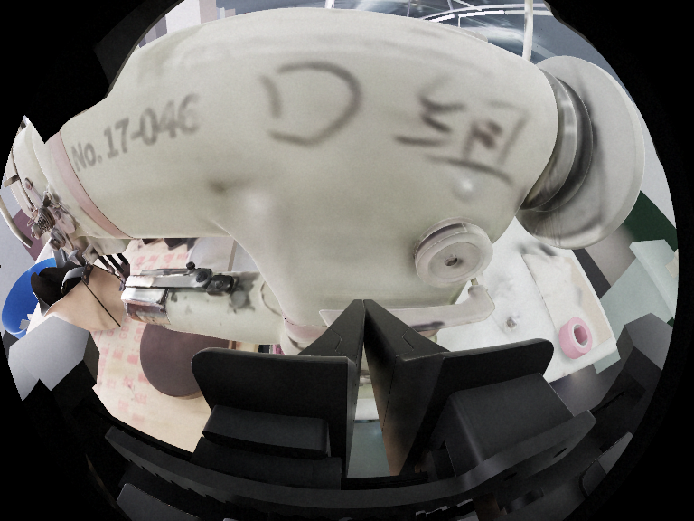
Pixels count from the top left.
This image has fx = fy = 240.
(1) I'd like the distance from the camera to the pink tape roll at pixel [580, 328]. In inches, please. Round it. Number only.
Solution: 13
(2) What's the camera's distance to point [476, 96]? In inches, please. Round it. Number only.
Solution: 3
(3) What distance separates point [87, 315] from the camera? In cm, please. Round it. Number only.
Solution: 28
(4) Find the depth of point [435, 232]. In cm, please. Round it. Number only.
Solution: 11
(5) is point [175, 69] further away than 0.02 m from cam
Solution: Yes
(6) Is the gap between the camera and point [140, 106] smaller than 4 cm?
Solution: No
